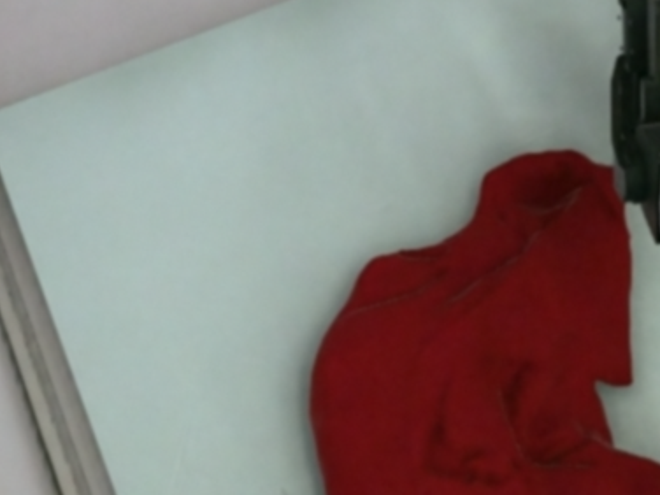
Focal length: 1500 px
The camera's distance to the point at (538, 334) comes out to 1009 millimetres.
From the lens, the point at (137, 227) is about 1121 millimetres away.
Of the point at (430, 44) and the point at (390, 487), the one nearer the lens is the point at (390, 487).
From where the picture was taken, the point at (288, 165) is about 1135 millimetres away.
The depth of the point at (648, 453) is 1026 millimetres.
